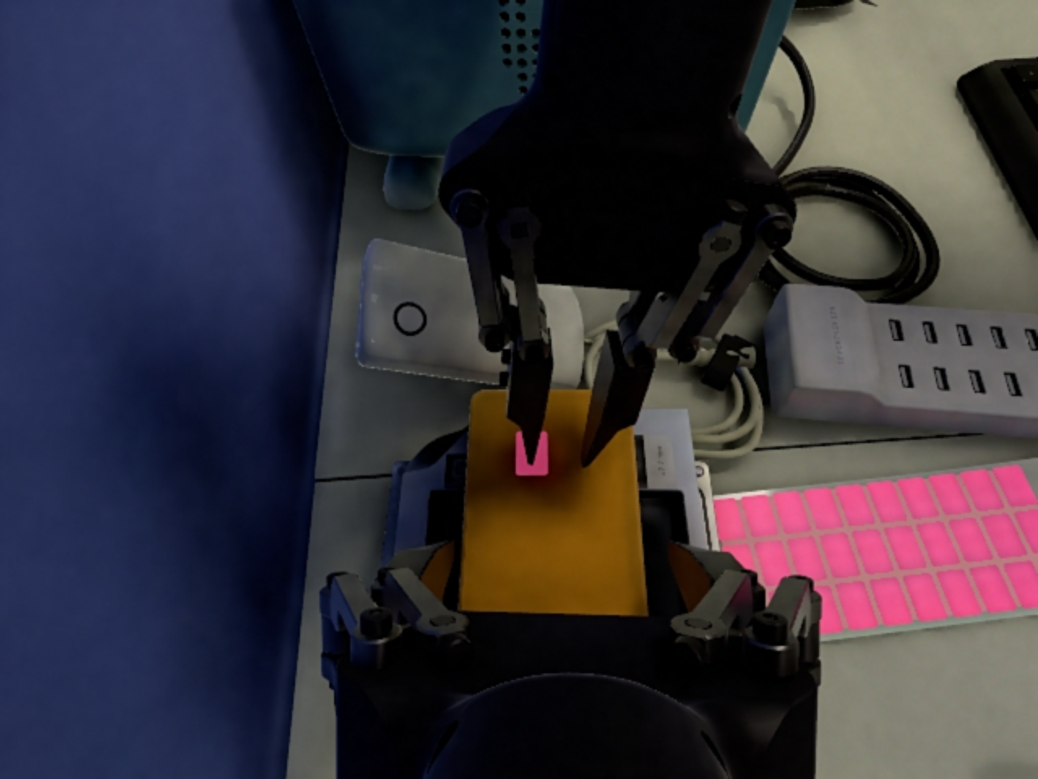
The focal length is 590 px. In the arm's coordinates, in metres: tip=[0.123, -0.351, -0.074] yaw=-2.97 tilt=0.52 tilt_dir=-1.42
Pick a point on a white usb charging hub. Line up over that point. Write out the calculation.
White usb charging hub: pixel (826, 344)
Where the gripper would land: (559, 550)
Error right in the picture: about 0.127 m
Error up in the picture: about 0.097 m
Picture right, in the arm's axes = (cos(yaw), sin(yaw)) = (cos(-2.97), sin(-2.97)) = (-0.985, -0.171)
Picture up, in the arm's axes = (-sin(yaw), cos(yaw)) = (0.171, -0.985)
Move = error right * picture right + error up * picture up = 0.127 * (-0.985, -0.171) + 0.097 * (0.171, -0.985) = (-0.109, -0.117) m
Target = tip + move = (0.123, -0.351) + (-0.109, -0.117) = (0.014, -0.468) m
Distance to move = sqrt((-0.109)^2 + (-0.117)^2) = 0.160 m
Lined up before the move (within 0.02 m)? 0.160 >= 0.02, so no
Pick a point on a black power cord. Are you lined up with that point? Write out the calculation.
Black power cord: pixel (855, 187)
Where the gripper would land: (559, 550)
Error right in the picture: about 0.183 m
Error up in the picture: about 0.226 m
Picture right, in the arm's axes = (cos(yaw), sin(yaw)) = (cos(-2.97), sin(-2.97)) = (-0.985, -0.171)
Picture up, in the arm's axes = (-sin(yaw), cos(yaw)) = (0.171, -0.985)
Move = error right * picture right + error up * picture up = 0.183 * (-0.985, -0.171) + 0.226 * (0.171, -0.985) = (-0.142, -0.254) m
Target = tip + move = (0.123, -0.351) + (-0.142, -0.254) = (-0.019, -0.605) m
Distance to move = sqrt((-0.142)^2 + (-0.254)^2) = 0.291 m
Lined up (within 0.02 m)? 0.291 >= 0.02, so no
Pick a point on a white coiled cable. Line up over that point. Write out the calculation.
White coiled cable: pixel (733, 357)
Where the gripper would land: (559, 550)
Error right in the picture: about 0.089 m
Error up in the picture: about 0.099 m
Picture right, in the arm's axes = (cos(yaw), sin(yaw)) = (cos(-2.97), sin(-2.97)) = (-0.985, -0.171)
Picture up, in the arm's axes = (-sin(yaw), cos(yaw)) = (0.171, -0.985)
Move = error right * picture right + error up * picture up = 0.089 * (-0.985, -0.171) + 0.099 * (0.171, -0.985) = (-0.071, -0.113) m
Target = tip + move = (0.123, -0.351) + (-0.071, -0.113) = (0.052, -0.464) m
Distance to move = sqrt((-0.071)^2 + (-0.113)^2) = 0.133 m
Lined up before the move (within 0.02 m)? 0.133 >= 0.02, so no
